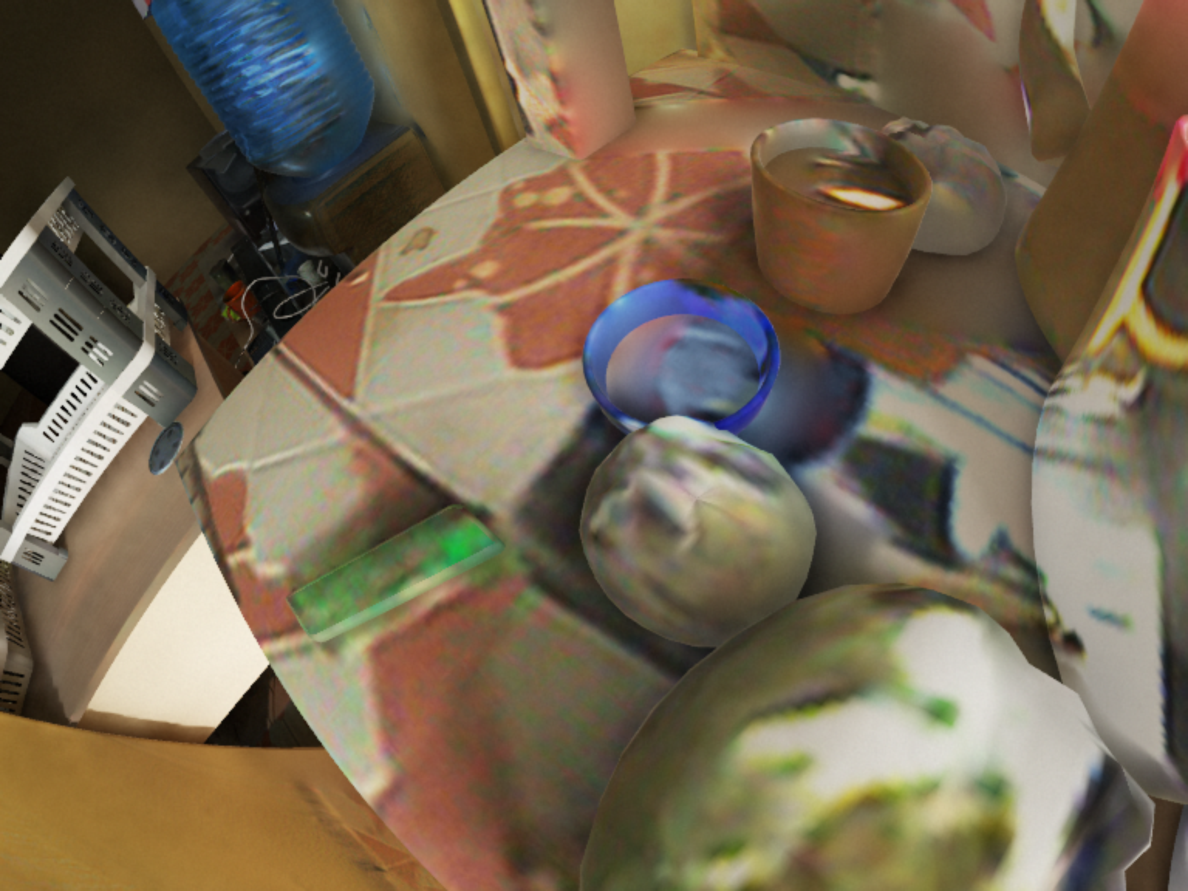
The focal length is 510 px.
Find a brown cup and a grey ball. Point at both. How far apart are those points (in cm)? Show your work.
Brown cup: pixel (856, 215), depth ≈ 13.9 cm
Grey ball: pixel (701, 554), depth ≈ 13.0 cm
Offset in the image plane ≈ 11.6 cm
Depth offset = 13.9 − 13.0 = 0.9 cm
Distance = √(offset in the image plane² + depth offset²) = √(11.6² + 0.9²) = 11.6 cm
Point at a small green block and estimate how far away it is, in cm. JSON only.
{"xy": [443, 543], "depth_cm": 16.8}
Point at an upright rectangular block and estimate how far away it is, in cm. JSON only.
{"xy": [542, 37], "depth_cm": 19.8}
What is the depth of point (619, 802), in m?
0.10
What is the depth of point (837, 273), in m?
0.16
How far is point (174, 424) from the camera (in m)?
0.49
